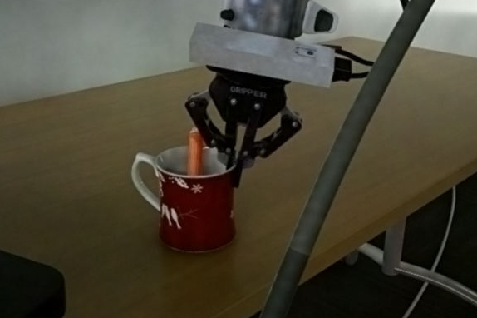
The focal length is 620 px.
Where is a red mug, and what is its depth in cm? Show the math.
Location: (181, 206)
Opposite edges: (184, 145), (184, 251)
Span in pixels = 251 - 145 = 106 px
Physical span ≈ 12.6 cm
Distance from the camera = focal length * physical span / span in pixels = 620 * 12.6 / 106 = 73.7 cm
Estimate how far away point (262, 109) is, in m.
0.659
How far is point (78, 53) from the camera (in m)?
1.291
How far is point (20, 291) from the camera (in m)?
0.303
